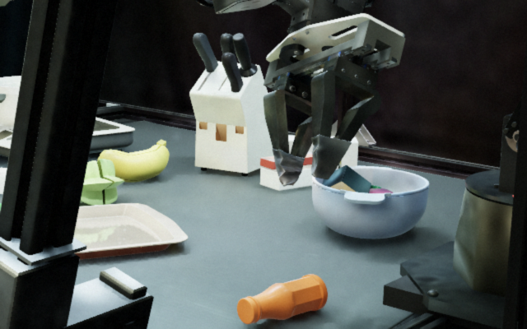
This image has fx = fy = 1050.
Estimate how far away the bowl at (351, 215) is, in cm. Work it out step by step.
Real size ~ 11.3 cm
Opposite edges: (312, 202), (427, 202)
Size in pixels = 427 - 312 = 115 px
Depth = focal length * real size / size in pixels = 1050 * 11.3 / 115 = 103.2 cm
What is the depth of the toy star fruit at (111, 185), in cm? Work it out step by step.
Real size ~ 4.7 cm
Opposite edges: (108, 159), (114, 201)
Size in pixels = sqrt((114 - 108)**2 + (201 - 159)**2) = 42 px
Depth = focal length * real size / size in pixels = 1050 * 4.7 / 42 = 117.5 cm
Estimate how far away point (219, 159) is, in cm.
130.7
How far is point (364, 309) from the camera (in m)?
0.847
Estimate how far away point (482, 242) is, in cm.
78.4
